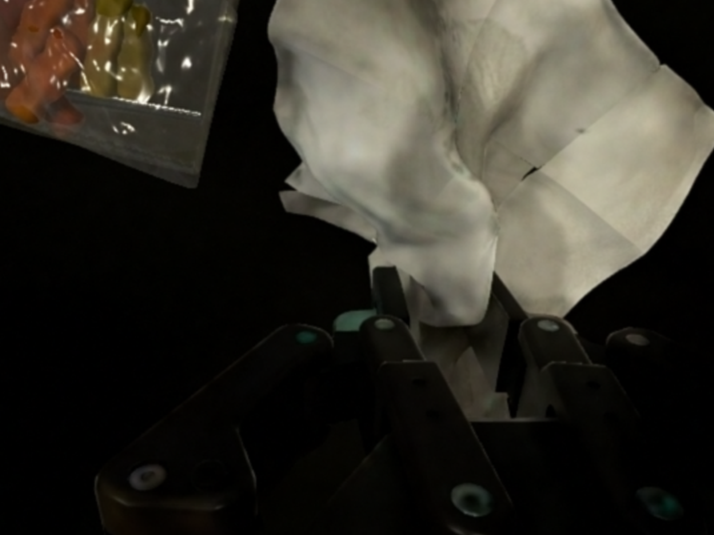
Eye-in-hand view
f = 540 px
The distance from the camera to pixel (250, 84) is 20.1 cm.
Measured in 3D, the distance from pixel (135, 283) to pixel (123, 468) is 17.8 cm.
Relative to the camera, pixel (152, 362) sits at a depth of 25.8 cm.
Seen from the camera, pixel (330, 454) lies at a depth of 26.5 cm.
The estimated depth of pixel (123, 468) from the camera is 7.8 cm.
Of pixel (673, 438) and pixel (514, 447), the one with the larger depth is pixel (673, 438).
